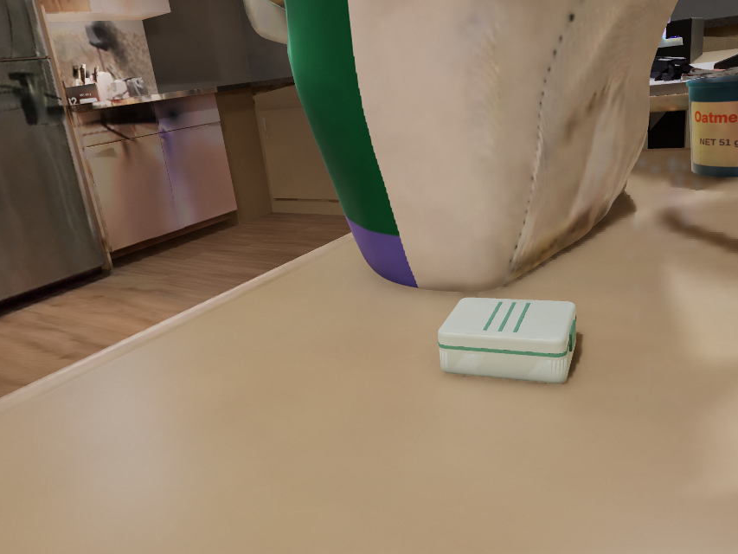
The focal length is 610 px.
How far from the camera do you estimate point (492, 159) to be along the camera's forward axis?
315mm

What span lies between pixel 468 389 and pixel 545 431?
0.04m

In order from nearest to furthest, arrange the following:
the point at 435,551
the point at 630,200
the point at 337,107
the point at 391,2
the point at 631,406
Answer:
the point at 435,551 < the point at 631,406 < the point at 391,2 < the point at 337,107 < the point at 630,200

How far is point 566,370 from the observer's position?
23.8 cm

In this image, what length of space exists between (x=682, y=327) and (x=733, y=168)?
1.034 ft

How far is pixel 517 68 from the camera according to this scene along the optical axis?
31.9 cm

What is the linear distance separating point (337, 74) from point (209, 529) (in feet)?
0.78

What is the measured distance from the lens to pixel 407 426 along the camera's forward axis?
0.22 m

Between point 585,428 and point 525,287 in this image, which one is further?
point 525,287

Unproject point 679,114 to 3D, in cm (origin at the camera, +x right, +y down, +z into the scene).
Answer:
(83.2, -43.5, 165.8)

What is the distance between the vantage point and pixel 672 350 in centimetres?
25.3

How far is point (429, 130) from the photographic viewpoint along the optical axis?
1.029ft

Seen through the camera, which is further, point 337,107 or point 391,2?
point 337,107

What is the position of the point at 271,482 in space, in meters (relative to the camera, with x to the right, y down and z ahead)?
(-0.032, 0.068, 0.201)

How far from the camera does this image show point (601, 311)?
0.976 ft

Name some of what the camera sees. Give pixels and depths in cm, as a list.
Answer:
- oatmeal cup (728,121): 50.3 cm

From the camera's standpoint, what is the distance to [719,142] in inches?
20.25

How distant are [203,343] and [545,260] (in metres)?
0.21
